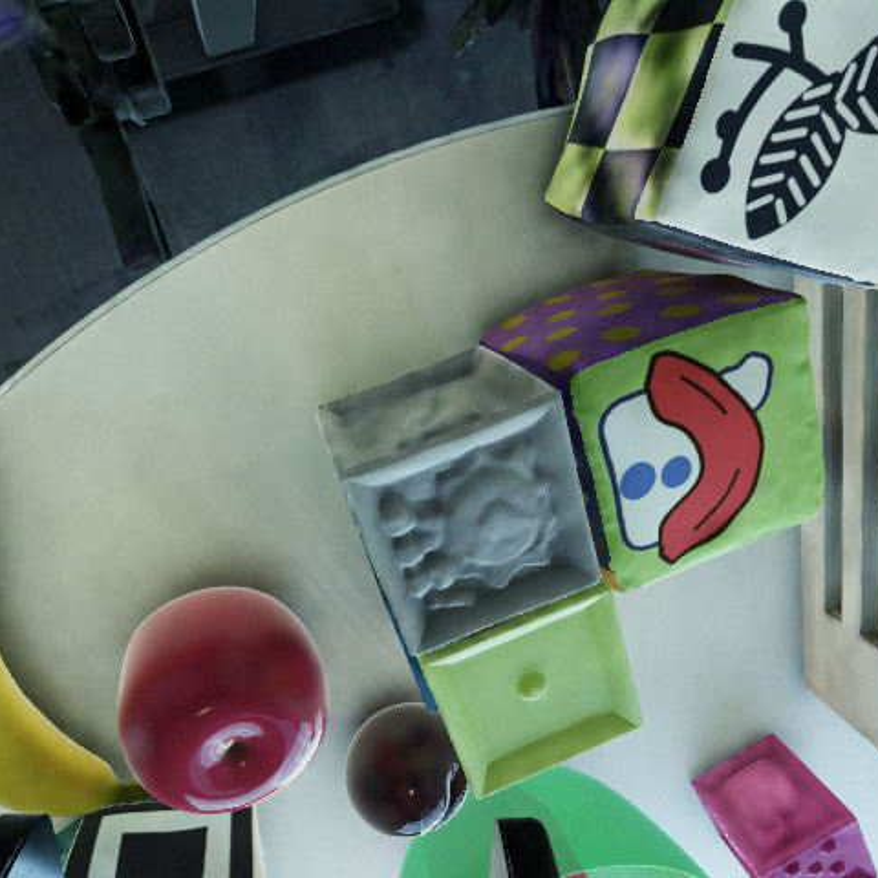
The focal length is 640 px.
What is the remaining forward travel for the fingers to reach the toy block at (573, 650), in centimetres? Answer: 7.4 centimetres
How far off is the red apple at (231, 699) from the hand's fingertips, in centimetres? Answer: 11.4 centimetres
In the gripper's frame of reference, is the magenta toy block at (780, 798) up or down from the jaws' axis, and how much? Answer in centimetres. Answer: down 18.9 centimetres
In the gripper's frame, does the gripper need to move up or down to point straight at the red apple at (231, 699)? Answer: down
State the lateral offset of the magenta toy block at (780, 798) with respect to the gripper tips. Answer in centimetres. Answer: right 22.3 centimetres
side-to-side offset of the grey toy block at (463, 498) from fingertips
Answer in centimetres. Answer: right 3.5 centimetres
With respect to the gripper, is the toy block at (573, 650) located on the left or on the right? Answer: right
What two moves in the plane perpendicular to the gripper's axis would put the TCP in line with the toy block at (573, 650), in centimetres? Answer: right 6.8 centimetres; down 2.1 centimetres
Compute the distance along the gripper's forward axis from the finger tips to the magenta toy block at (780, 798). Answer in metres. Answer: 0.184 metres
